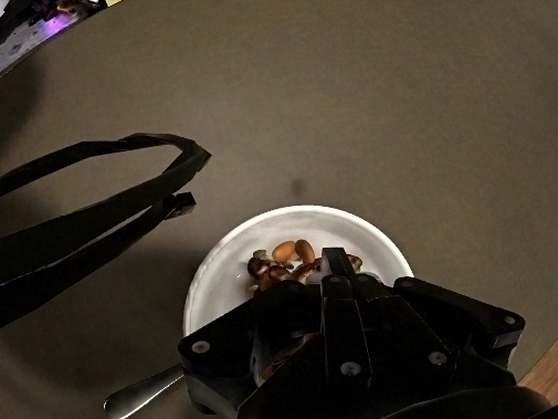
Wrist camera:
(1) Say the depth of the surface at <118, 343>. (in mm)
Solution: About 235mm from the camera.
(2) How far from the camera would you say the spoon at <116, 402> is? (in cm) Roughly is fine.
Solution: Estimated at 14cm.
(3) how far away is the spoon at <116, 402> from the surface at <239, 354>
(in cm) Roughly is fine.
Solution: They're about 13cm apart.
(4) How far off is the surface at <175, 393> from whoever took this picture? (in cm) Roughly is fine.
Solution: The depth is 23cm.
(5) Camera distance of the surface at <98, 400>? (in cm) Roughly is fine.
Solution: I'd say 22cm.
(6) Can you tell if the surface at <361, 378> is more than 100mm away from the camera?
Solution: No
